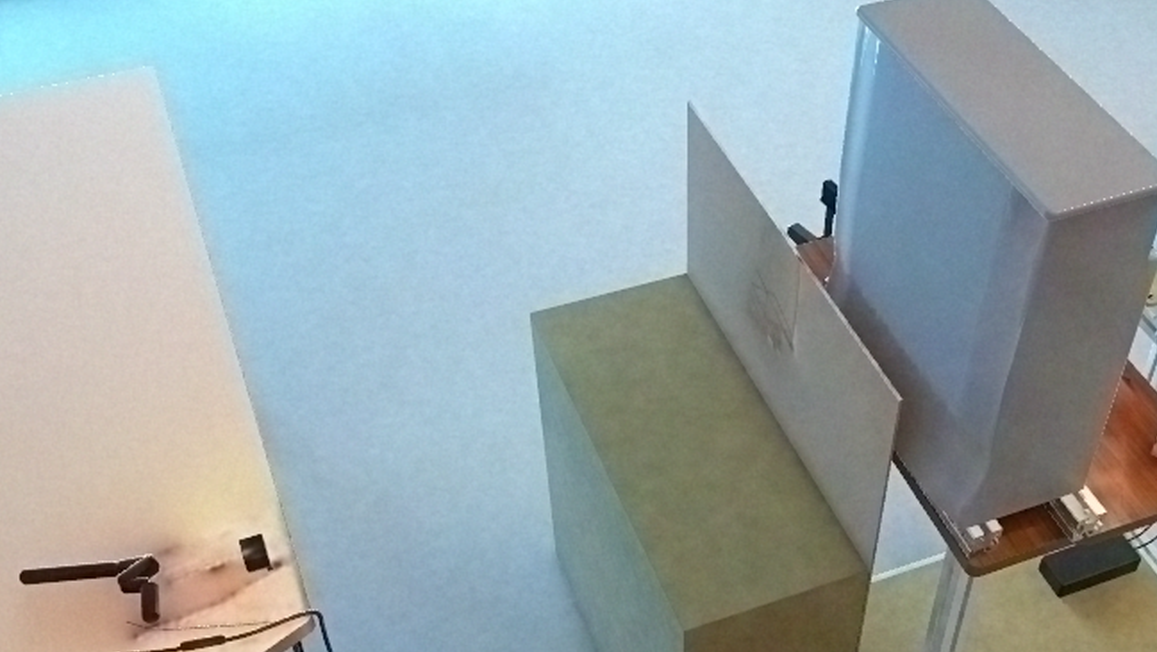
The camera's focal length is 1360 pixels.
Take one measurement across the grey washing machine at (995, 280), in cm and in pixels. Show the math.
Actual size ≈ 52.7 cm
Opposite edges: (969, 526), (1023, 32)
Size in the image = √((1023 − 969)² + (526 − 32)²) = 497 px
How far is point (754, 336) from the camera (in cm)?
190.3
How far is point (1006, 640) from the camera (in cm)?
221.9
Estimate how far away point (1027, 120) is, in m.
1.300
